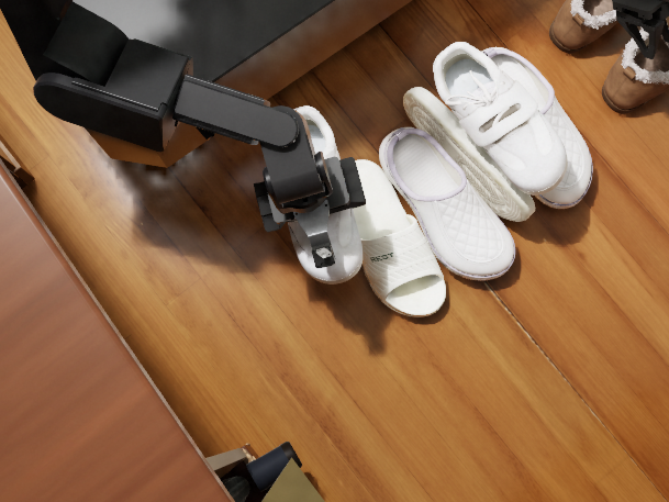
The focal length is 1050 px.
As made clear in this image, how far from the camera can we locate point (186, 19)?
1405mm

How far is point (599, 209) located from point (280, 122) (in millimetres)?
603

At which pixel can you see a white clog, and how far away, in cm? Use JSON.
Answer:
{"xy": [414, 159], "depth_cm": 158.0}

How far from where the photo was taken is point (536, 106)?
1.470m

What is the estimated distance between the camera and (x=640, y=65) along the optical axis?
162.3cm

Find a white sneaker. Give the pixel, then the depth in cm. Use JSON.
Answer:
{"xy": [461, 78], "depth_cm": 154.8}

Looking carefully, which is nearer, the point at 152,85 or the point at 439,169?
the point at 152,85

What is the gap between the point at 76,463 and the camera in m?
0.806

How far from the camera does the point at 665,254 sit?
160.0 cm

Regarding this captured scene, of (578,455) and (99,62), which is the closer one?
(99,62)

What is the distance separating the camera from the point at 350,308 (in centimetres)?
158.8

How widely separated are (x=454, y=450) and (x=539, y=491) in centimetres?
13.8

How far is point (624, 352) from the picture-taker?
5.173 ft

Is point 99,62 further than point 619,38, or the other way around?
point 619,38

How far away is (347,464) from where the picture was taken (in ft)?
5.089

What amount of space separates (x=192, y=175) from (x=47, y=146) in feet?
0.756

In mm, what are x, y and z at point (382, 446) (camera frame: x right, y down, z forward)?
(72, 290, 1555)

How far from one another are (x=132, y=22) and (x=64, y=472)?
2.518 feet

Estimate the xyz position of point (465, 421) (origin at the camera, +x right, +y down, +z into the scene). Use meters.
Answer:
(0.194, 0.253, 1.561)
